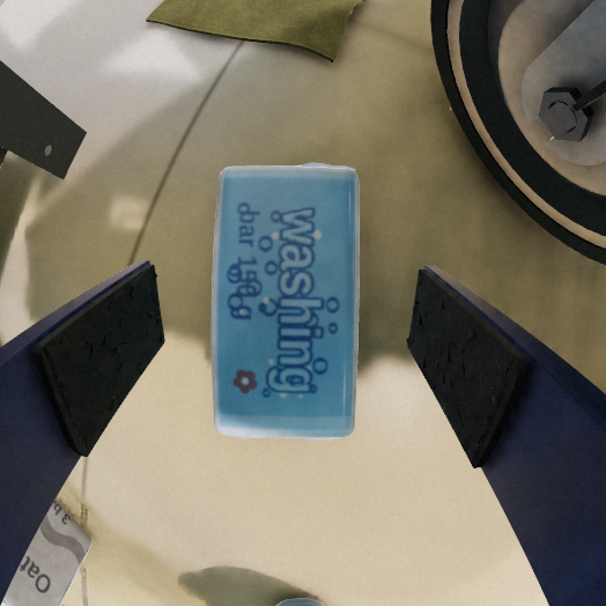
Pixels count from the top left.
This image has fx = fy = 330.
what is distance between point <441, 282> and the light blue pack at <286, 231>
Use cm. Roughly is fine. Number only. 5
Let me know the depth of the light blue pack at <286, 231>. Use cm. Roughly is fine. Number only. 11
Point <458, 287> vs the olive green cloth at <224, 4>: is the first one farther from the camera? No
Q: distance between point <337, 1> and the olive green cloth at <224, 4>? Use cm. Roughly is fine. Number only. 8
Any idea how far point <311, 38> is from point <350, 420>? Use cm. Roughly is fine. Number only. 21
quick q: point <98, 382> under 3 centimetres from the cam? No
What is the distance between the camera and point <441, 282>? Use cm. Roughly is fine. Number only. 8
